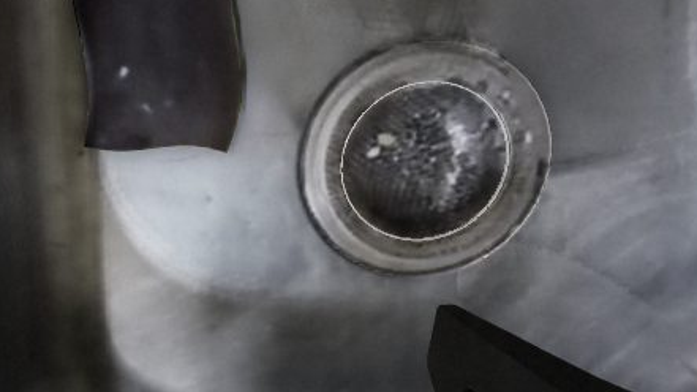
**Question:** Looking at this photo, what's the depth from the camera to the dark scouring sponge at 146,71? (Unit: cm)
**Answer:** 27

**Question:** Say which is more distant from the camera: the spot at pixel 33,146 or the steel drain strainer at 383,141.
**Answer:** steel drain strainer at 383,141

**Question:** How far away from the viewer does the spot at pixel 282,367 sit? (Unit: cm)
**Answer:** 34

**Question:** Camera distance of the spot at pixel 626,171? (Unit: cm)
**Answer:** 35

